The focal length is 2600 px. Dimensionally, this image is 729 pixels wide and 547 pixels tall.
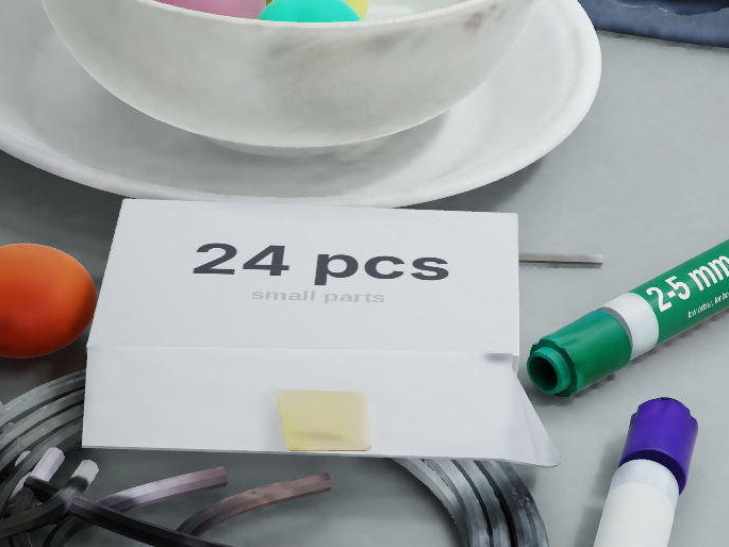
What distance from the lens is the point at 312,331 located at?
708 millimetres

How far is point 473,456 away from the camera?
677 mm

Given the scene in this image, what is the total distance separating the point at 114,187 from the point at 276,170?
77 mm

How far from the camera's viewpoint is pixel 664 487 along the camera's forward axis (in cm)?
68.2

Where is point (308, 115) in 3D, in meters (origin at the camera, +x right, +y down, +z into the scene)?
(-0.017, -0.048, 0.786)

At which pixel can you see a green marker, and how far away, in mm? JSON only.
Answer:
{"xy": [718, 271], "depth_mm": 773}

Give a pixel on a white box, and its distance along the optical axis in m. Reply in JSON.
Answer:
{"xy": [184, 288], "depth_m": 0.721}

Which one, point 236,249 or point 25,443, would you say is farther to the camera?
point 236,249

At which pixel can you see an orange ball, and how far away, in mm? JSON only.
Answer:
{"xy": [26, 292], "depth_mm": 729}

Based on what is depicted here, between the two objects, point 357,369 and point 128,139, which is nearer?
point 357,369

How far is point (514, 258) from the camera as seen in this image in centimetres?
74.5

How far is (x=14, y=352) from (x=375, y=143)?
0.572 feet

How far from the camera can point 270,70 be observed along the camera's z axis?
0.77 m

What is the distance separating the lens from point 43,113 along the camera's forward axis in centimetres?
85.8

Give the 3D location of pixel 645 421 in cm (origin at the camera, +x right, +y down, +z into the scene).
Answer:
(7.7, 4.0, 70.6)

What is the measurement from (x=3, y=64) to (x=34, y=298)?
0.16 meters

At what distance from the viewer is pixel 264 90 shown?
0.78m

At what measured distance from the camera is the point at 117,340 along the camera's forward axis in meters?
0.70

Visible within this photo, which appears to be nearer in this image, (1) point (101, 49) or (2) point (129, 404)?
(2) point (129, 404)

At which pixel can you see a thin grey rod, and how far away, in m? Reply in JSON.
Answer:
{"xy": [589, 259], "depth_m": 0.803}
